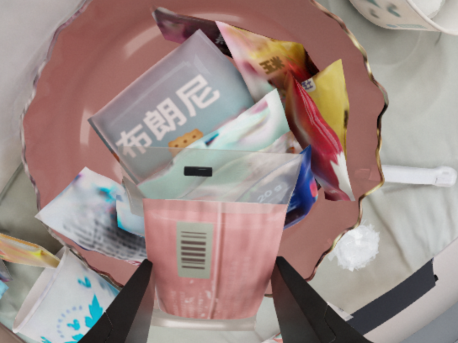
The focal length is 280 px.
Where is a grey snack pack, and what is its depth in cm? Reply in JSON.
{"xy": [152, 113], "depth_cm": 15.9}
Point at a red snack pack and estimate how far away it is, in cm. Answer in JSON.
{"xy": [320, 134], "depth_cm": 14.2}
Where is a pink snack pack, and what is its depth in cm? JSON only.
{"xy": [209, 194], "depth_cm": 9.8}
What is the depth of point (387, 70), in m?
0.185
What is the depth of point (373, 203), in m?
0.227
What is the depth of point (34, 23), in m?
0.103
